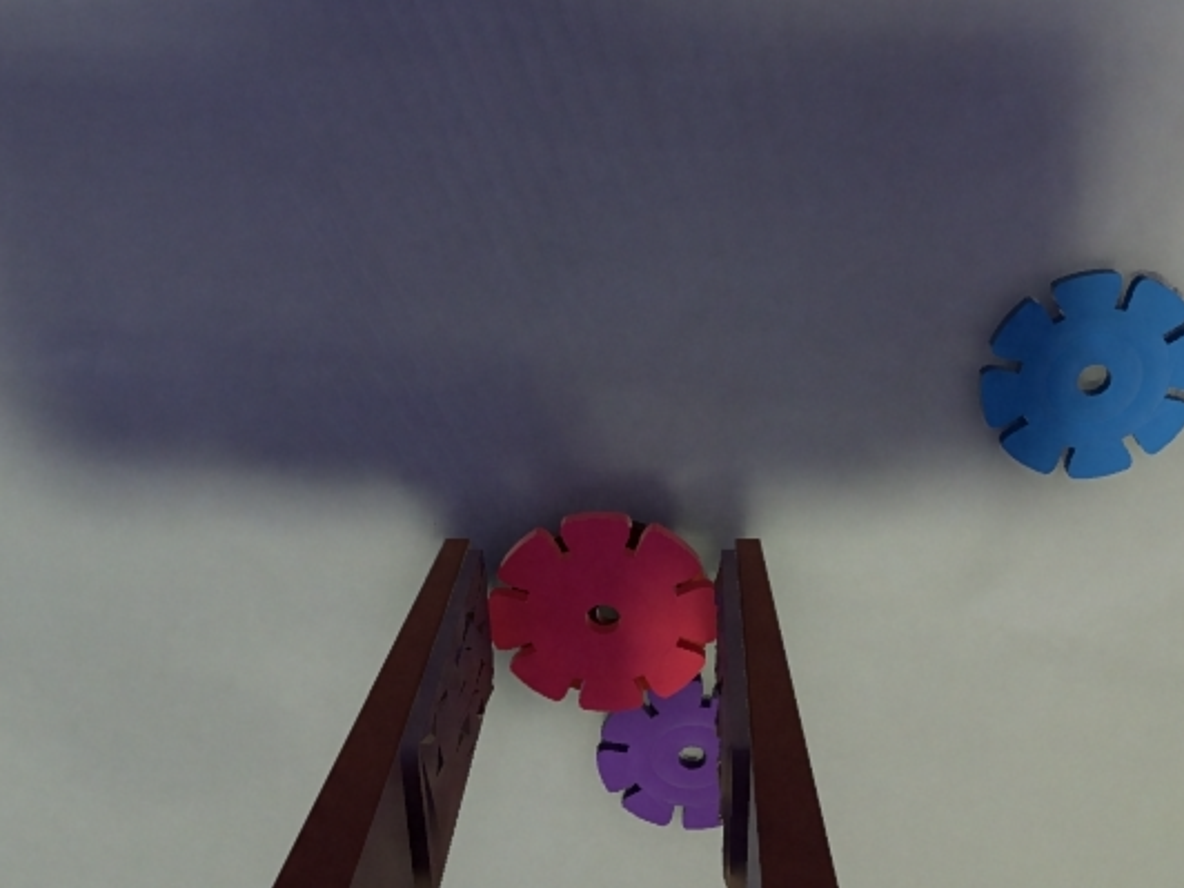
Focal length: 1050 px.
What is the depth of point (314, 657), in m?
0.175
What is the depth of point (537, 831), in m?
0.190
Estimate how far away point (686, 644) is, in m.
0.152
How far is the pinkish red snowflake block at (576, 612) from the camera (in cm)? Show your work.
True size ~ 3.2 cm
Edge pixels: (490, 612), (716, 612)
Size in the image = 716 - 490 = 226 px
Distance = focal length * true size / size in the image = 1050 * 3.2 / 226 = 14.9 cm
